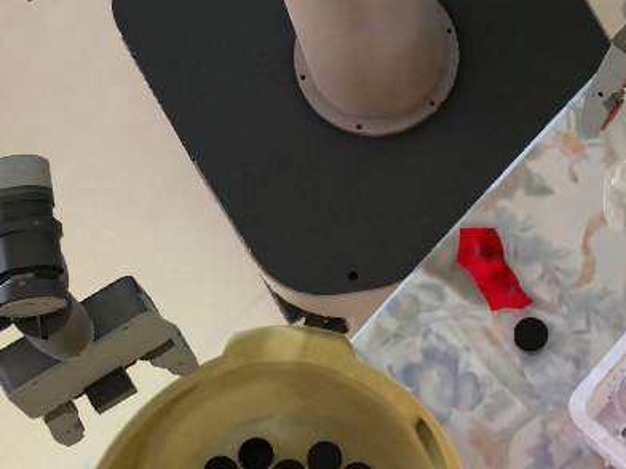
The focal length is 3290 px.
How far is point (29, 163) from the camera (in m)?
2.662
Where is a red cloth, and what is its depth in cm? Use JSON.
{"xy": [484, 257], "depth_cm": 329.3}
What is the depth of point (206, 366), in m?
3.150
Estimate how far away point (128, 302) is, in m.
2.810
